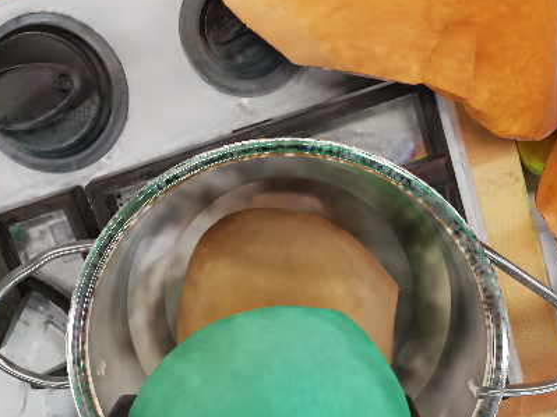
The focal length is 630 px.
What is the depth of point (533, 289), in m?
0.184
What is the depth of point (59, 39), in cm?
22.6
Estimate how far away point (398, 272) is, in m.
0.236
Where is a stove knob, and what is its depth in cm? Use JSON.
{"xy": [49, 119], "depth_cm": 22.9}
